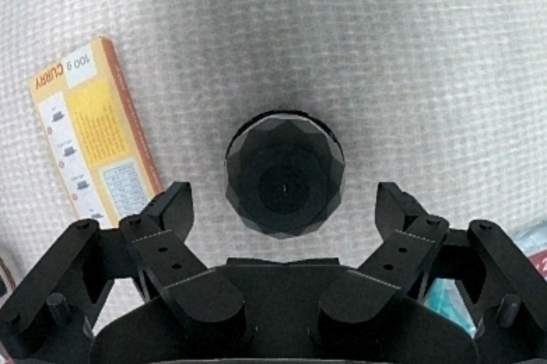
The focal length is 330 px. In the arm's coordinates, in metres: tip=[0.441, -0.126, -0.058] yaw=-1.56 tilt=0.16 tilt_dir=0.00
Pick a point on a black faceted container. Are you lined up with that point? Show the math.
Black faceted container: at (266, 189)
Going straight down, the gripper lands at: (284, 191)
Error right in the picture ≈ -0.009 m
Error up in the picture ≈ 0.001 m
Picture right, in the arm's axes = (cos(yaw), sin(yaw)) = (cos(-1.56), sin(-1.56)) = (0.011, -1.000)
Picture up, in the arm's axes = (-sin(yaw), cos(yaw)) = (1.000, 0.011)
Move = error right × picture right + error up × picture up = -0.009 × (0.011, -1.000) + 0.001 × (1.000, 0.011) = (0.001, 0.009) m
New position = tip + move = (0.441, -0.126) + (0.001, 0.009) = (0.442, -0.117) m
Length of the move = √(0.001² + 0.009²) = 0.009 m
Lined up (within 0.02 m)? 0.009 < 0.02, so yes
